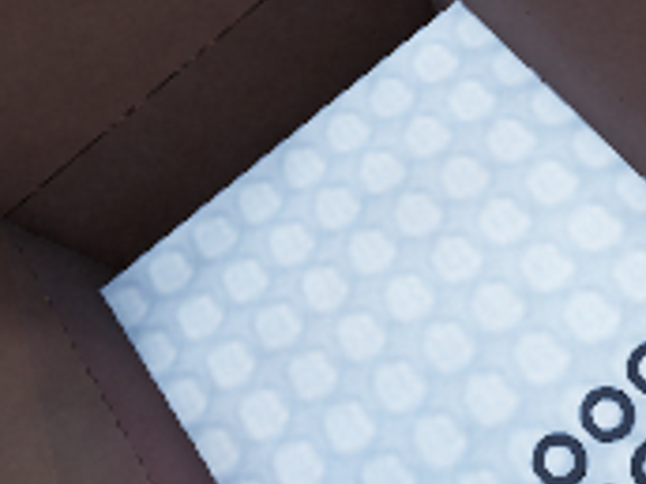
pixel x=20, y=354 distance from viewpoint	11 inches
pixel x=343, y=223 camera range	13 inches
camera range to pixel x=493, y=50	13 inches
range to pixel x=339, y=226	13 inches
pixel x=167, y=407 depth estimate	13 inches
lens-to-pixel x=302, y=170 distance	13 inches
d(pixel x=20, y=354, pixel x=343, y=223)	5 inches
